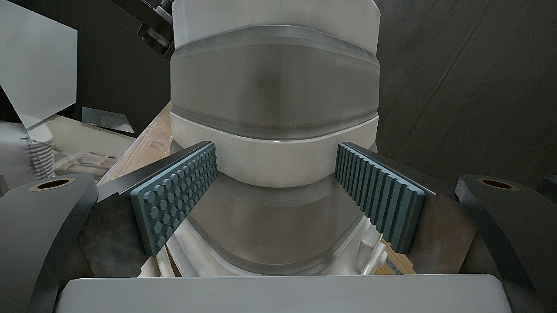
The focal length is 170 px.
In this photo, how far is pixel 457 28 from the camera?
51.3cm

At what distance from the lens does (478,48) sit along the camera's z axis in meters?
0.466

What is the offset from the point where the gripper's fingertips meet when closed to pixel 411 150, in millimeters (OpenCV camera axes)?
(428, -20, 442)

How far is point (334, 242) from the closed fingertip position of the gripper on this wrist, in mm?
72

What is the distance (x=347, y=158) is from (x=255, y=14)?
0.081 meters

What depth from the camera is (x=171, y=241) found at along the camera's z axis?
16.5cm

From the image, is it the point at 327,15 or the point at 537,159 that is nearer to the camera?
the point at 327,15

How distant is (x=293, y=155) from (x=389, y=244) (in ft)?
1.385

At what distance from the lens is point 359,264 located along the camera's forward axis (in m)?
0.142

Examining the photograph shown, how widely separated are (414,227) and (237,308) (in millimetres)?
54

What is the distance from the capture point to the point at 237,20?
0.085 meters

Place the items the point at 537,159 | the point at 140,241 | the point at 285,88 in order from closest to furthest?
1. the point at 140,241
2. the point at 285,88
3. the point at 537,159

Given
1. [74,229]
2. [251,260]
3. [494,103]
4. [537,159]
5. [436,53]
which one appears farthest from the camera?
[436,53]

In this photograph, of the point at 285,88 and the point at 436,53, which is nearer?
the point at 285,88

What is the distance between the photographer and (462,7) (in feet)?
1.680

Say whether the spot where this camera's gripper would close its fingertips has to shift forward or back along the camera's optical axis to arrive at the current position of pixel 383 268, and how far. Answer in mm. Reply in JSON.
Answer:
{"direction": "forward", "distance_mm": 193}

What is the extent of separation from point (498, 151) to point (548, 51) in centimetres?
22.8

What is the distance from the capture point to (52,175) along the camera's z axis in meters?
1.167

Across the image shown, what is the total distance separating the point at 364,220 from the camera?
14.7 centimetres

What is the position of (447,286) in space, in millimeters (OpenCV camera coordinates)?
(21, 16, 21)

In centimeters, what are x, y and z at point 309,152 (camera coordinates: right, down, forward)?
(1.6, -0.2, 9.0)

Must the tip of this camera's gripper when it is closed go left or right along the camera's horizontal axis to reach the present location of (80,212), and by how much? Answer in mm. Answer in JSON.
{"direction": "left", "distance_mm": 32}

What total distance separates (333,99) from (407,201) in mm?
66

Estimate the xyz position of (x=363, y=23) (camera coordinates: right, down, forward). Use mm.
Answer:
(56, -88, 114)

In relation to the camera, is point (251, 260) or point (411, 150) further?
point (411, 150)

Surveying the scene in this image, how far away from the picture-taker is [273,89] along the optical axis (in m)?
0.080

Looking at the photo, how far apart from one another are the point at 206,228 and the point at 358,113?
13.4 centimetres
